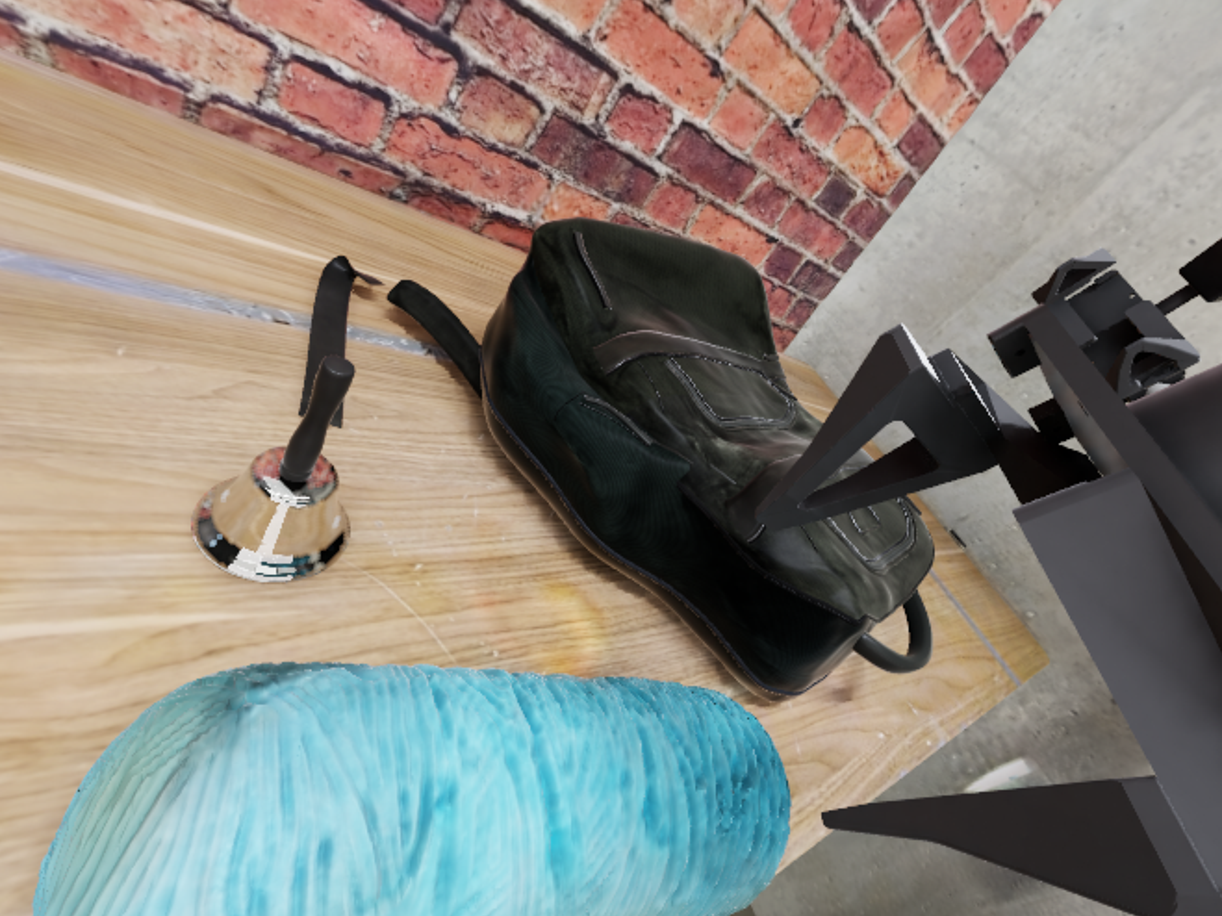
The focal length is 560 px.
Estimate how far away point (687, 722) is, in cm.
26.6
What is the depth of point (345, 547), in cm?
33.1
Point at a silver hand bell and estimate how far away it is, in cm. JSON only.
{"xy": [271, 520], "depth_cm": 28.3}
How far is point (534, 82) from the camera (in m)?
0.612
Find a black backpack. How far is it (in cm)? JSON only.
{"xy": [609, 436], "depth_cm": 38.7}
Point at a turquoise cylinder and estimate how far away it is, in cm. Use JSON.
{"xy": [562, 788], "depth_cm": 20.8}
